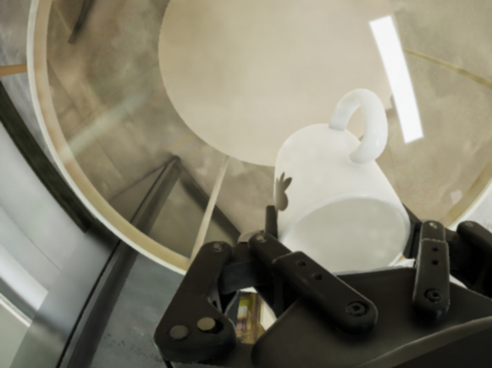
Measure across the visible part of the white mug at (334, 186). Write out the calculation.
Real size: about 6.0 cm
Opposite edges: (274, 200), (384, 175)
Size in pixels = sqrt((384 - 274)^2 + (200 - 175)^2) = 113 px
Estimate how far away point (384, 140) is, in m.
0.12
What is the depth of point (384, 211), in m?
0.16
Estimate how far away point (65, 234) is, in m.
0.79
